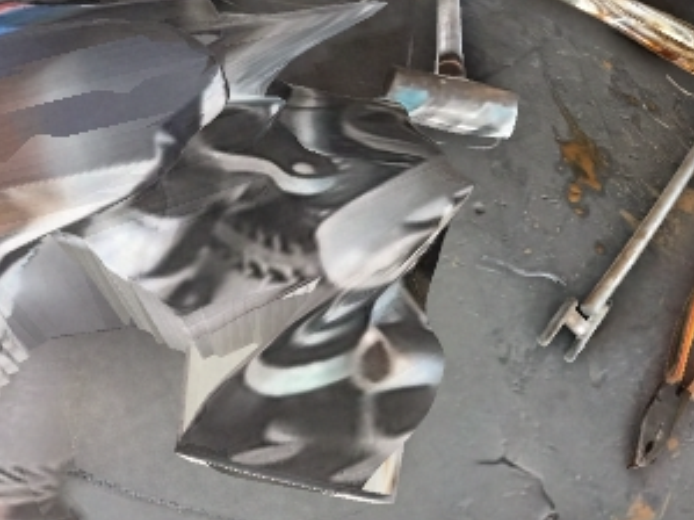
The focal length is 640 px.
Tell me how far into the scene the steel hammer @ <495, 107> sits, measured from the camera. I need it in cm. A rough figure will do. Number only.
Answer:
50
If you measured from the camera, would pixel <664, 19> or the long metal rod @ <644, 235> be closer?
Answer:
long metal rod @ <644, 235>
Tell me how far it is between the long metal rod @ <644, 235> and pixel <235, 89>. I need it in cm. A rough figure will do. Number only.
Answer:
35
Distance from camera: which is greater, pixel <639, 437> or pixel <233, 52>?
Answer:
pixel <639, 437>
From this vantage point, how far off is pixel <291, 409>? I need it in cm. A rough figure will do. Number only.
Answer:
36
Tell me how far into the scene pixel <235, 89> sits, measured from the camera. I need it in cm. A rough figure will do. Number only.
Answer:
34
